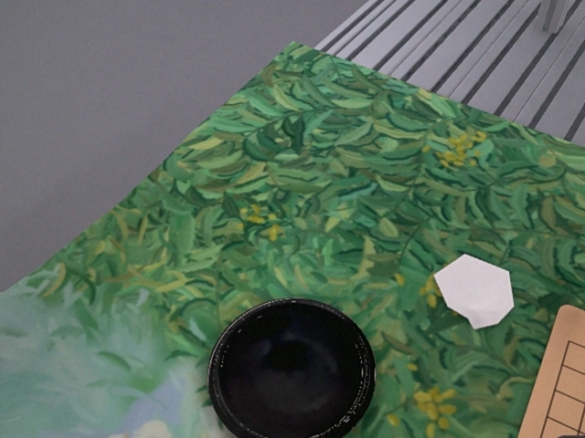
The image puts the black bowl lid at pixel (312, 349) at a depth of 470 mm.
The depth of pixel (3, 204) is 1642 mm.
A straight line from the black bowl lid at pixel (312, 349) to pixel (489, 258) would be 186 mm long.
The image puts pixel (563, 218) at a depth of 558 mm.
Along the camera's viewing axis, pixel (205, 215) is 573 mm out.
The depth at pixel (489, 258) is 529 mm.
